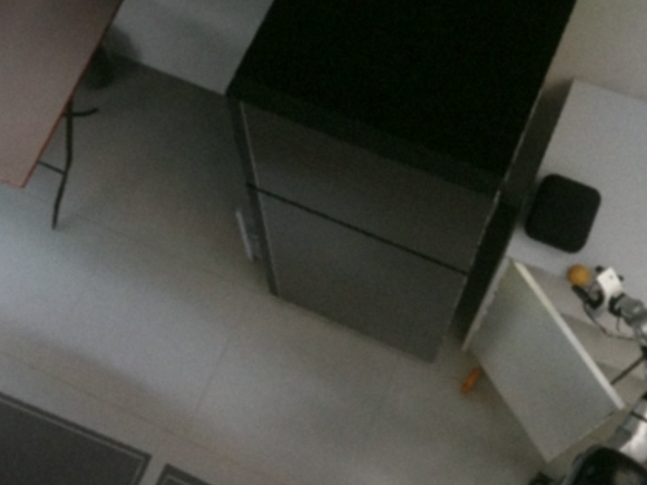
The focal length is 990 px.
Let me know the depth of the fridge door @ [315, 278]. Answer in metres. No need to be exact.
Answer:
3.3 meters
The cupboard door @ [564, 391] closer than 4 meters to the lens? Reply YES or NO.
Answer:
YES
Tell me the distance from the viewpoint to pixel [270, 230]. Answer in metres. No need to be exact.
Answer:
3.0 meters
